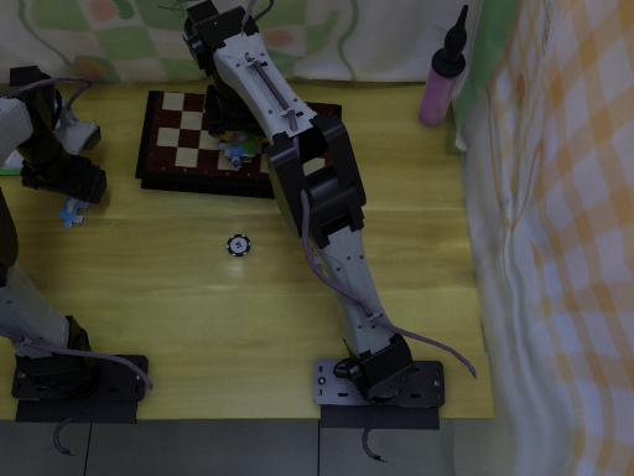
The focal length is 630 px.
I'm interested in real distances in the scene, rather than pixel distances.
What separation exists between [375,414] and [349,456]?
2.448ft

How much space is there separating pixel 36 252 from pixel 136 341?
23.6 cm

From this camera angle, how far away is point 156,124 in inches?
43.16

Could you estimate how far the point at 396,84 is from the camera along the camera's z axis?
1.184 m

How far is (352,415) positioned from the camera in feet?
3.154

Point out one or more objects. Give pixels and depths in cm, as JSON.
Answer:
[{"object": "round chip", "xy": [243, 247], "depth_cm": 106.0}]

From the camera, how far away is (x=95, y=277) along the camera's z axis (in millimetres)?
1043

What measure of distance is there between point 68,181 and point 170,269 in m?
0.210

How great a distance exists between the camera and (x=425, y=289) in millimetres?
1040

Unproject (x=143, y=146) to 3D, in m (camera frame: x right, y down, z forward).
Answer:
(-0.297, -0.155, 1.081)

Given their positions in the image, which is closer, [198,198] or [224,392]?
[224,392]

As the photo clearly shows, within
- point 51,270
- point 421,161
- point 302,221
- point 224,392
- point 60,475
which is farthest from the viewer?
point 60,475

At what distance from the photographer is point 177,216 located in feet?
3.556

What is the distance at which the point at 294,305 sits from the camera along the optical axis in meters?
1.029

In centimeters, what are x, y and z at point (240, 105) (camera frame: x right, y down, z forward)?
(-11.0, -19.0, 91.4)

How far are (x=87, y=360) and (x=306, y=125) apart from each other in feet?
1.543

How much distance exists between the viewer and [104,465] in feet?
5.358

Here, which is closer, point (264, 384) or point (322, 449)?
point (264, 384)
